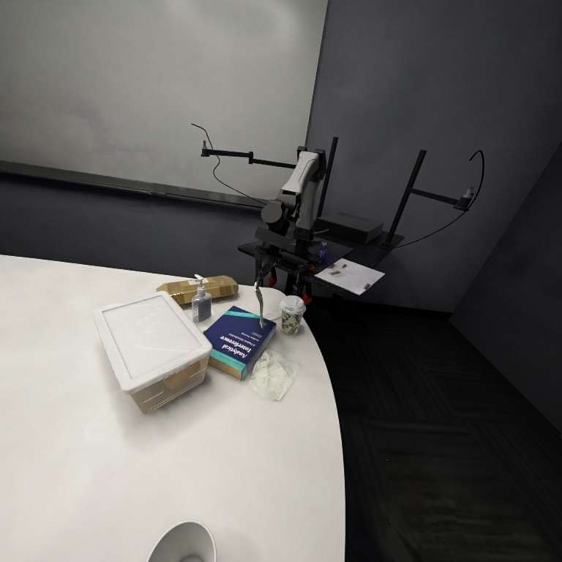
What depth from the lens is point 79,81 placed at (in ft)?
4.820

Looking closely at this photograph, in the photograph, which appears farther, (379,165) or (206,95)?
(379,165)

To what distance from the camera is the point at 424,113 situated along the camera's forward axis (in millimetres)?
1548

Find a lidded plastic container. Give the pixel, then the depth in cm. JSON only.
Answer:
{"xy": [178, 386], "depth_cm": 55.5}

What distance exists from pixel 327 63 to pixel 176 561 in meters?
2.151

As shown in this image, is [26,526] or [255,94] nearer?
[26,526]

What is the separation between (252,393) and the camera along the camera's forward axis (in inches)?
24.41

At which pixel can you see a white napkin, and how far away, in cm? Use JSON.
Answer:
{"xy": [267, 377], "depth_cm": 66.1}

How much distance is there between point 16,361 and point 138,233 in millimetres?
1618

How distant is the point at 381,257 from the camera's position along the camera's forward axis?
1.270m

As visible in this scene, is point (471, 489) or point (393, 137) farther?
point (393, 137)

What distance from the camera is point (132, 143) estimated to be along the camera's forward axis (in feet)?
5.361

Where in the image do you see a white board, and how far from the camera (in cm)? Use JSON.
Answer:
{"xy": [359, 276], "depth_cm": 100.7}

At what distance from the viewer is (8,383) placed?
55.4 centimetres

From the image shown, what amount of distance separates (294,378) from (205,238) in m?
1.644

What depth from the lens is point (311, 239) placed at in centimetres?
100.5

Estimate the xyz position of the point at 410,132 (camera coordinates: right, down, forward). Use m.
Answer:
(0.912, -1.052, 1.603)

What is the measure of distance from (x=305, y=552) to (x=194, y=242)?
2.002 metres

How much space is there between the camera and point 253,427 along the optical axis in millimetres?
544

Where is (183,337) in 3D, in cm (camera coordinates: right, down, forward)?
(-25.8, 15.0, 59.9)

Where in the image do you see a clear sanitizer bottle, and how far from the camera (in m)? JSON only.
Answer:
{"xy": [205, 304], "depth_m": 0.798}
